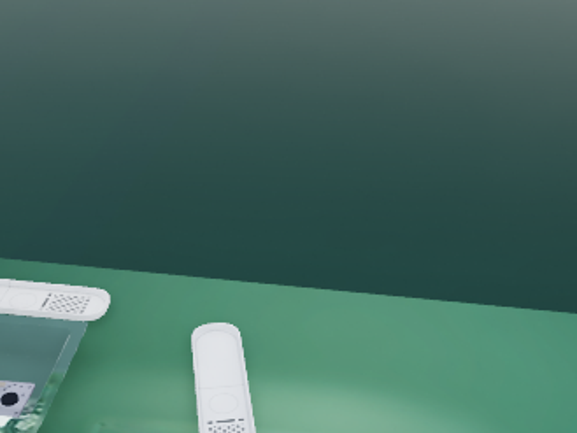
From the lens, the white remote case seen at (218,418) is about 596 mm away.
From the lens, the surface at (86,314) is about 683 mm away.
As far as I can tell, the surface at (200,349) is 657 mm from the camera.
Seen from the camera, the surface at (32,363) lies at a depth of 641 mm.
